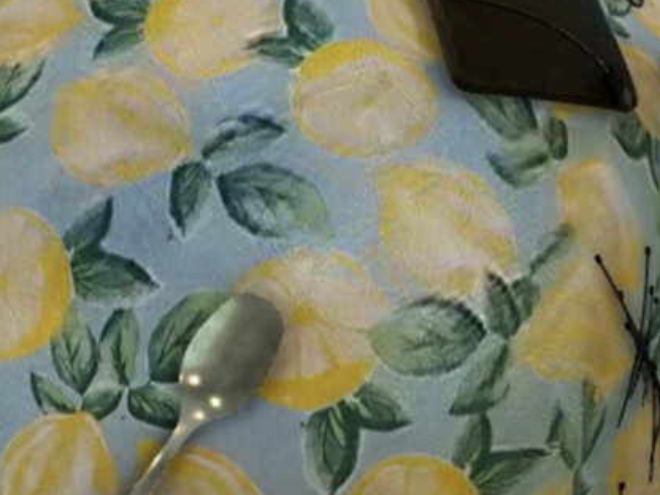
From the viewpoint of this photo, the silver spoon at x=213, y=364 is 8 inches away.
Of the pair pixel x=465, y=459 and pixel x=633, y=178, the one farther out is pixel x=633, y=178.
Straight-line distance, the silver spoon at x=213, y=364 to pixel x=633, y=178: 11 inches.
